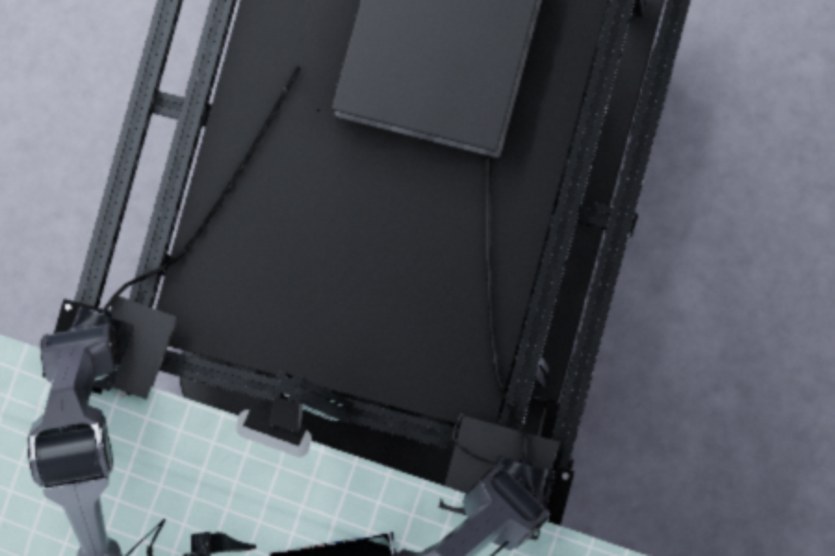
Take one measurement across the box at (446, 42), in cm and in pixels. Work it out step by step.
Physical span ~ 23.4 cm
Edges: (356, 18), (525, 63)
Apparent span = sqrt((525 - 356)**2 + (63 - 18)**2) = 175 px
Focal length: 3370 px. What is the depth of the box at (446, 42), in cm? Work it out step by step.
Depth = focal length * physical span / apparent span = 3370 * 23.4 / 175 = 450.6 cm
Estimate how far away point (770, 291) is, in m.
5.176
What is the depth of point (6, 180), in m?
5.351
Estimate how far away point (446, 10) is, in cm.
449.9
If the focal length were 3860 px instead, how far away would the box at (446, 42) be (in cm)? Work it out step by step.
Depth = focal length * physical span / apparent span = 3860 * 23.4 / 175 = 516.1 cm
